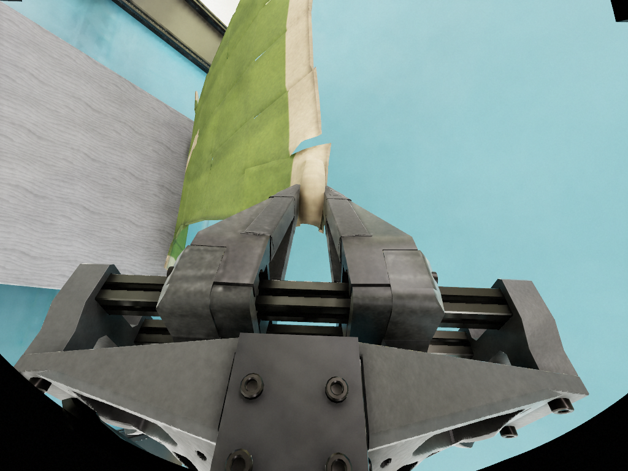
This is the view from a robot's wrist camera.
z offset point 574,220 from point 523,324 = 25.6 cm
z offset point 102,172 from point 556,191 = 10.0 cm
z offset point 157,168 from point 354,246 = 44.0 cm
point 139,2 distance from viewpoint = 67.7 cm
3D dist point 523,324 to point 102,172 = 55.3 cm
dist point 354,246 to point 139,2 = 88.7 cm
point 157,168–point 556,191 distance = 60.4 cm
